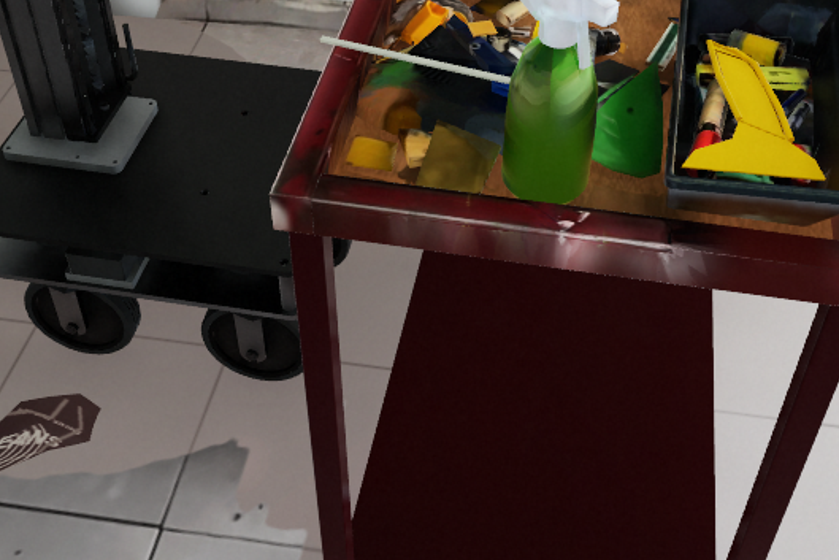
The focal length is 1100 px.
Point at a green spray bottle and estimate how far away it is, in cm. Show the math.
Pixel: (555, 105)
Opposite edges: (510, 80), (597, 85)
Apparent size = √((597 − 510)² + (85 − 80)²) = 87 px
Actual size ≈ 7.0 cm
Depth = focal length × actual size ÷ apparent size = 1100 × 7.0 ÷ 87 = 88.5 cm
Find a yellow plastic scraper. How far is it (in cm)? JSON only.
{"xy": [782, 159], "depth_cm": 93.7}
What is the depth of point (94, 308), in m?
1.802
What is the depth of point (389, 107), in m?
1.020
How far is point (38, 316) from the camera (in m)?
1.839
